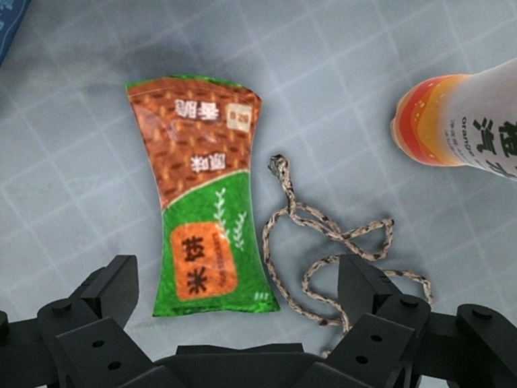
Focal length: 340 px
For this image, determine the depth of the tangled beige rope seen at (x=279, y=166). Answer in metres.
about 0.28 meters
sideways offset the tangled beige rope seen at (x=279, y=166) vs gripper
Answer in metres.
right 0.03 meters
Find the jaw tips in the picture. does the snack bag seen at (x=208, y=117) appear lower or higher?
higher
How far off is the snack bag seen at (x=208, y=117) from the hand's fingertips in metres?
about 0.13 meters
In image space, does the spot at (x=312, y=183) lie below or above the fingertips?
above
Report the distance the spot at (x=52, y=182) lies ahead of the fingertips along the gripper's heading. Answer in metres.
about 0.15 meters
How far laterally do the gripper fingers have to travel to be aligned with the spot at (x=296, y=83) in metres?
right 0.05 meters
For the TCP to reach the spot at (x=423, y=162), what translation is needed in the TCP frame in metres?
right 0.14 meters / up 0.03 meters / forward 0.11 meters
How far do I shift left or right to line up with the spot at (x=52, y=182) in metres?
left 0.15 meters
